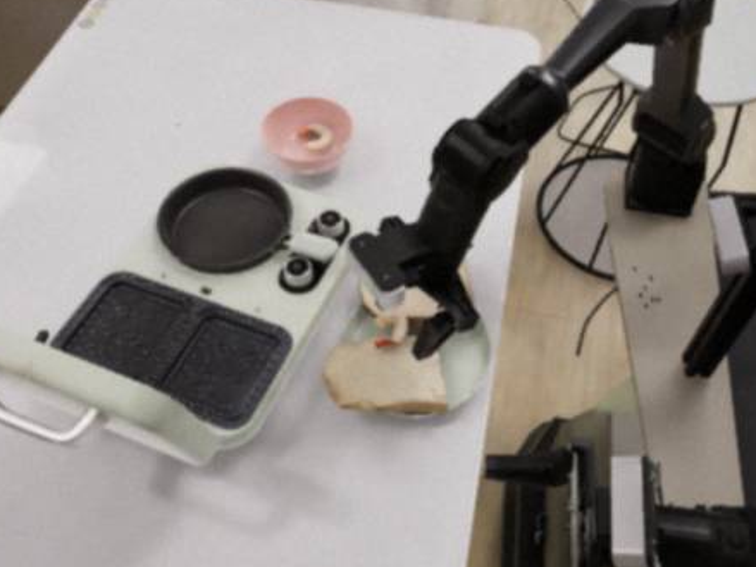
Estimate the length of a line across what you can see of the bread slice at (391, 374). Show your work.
Real span ~ 13.6 cm
Edge pixels: (322, 374), (442, 374)
Span in the image = 442 - 322 = 120 px
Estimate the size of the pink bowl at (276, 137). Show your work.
Real span ~ 12.9 cm
Edge pixels: (260, 135), (352, 135)
Span in the image = 352 - 260 = 92 px
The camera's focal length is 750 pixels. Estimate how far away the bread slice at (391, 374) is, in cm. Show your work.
Distance from the camera = focal length * real span / span in the image = 750 * 13.6 / 120 = 85.0 cm
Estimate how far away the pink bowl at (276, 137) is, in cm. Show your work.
Distance from the camera = focal length * real span / span in the image = 750 * 12.9 / 92 = 105.2 cm
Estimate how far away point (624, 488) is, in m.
0.535
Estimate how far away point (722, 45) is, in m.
1.584
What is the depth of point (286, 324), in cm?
86.3
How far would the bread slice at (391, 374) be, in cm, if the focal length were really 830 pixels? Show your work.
Distance from the camera = focal length * real span / span in the image = 830 * 13.6 / 120 = 94.1 cm
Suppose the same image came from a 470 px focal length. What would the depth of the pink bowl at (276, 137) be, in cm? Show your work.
Distance from the camera = focal length * real span / span in the image = 470 * 12.9 / 92 = 65.9 cm
